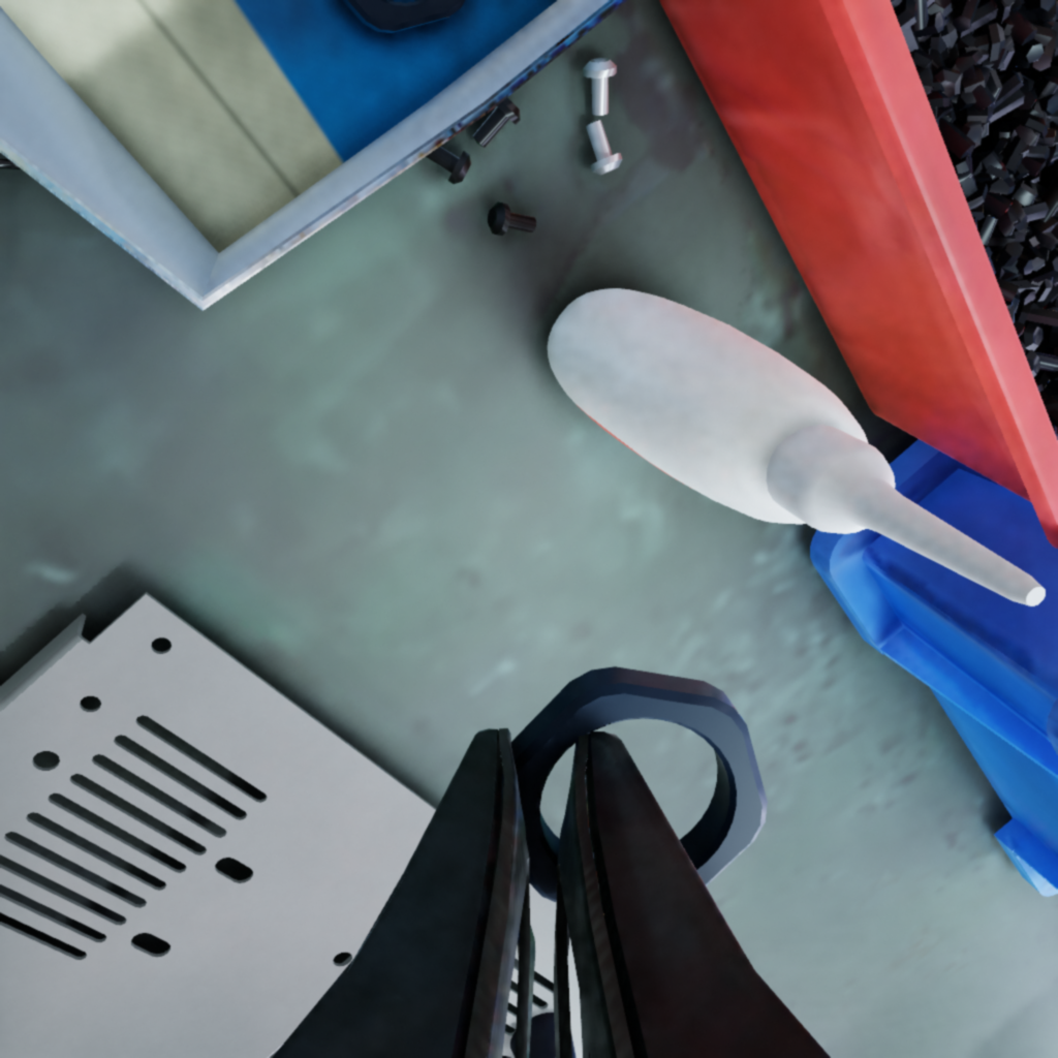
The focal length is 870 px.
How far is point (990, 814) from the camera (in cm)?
29.7
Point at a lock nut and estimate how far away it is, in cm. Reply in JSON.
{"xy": [616, 694], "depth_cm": 8.3}
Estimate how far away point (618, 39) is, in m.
0.159
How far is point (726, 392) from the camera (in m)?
0.128
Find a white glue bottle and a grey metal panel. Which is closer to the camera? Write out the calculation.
White glue bottle: pixel (716, 377), depth: about 13.0 cm
Grey metal panel: pixel (325, 825), depth: about 19.9 cm
Compare the depths: 13.0 < 19.9
Closer: white glue bottle
